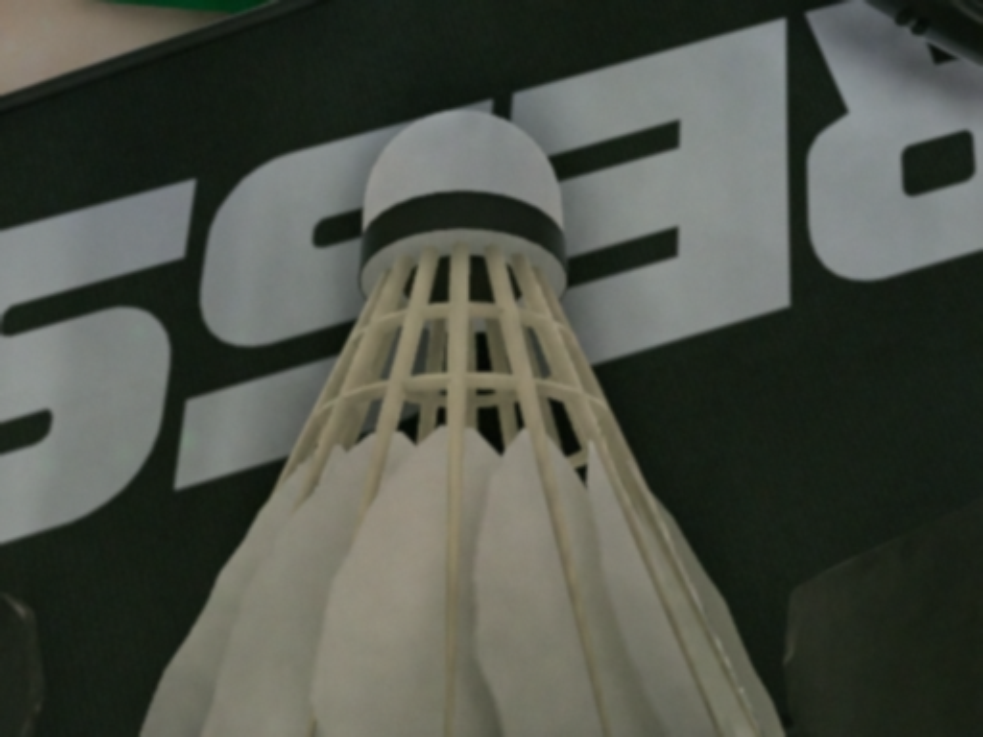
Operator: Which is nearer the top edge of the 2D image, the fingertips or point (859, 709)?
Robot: The fingertips are nearer the top of the 2D image than point (859, 709).
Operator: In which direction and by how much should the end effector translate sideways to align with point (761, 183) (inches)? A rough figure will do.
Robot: Compared with the fingertips, point (761, 183) sits off to the side by 2 in to the right.
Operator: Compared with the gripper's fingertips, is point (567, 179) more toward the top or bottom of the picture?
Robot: Point (567, 179) is nearer the top of the picture than the gripper's fingertips.
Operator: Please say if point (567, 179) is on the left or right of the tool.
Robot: Aligning the TCP with point (567, 179) requires a shift to the right.
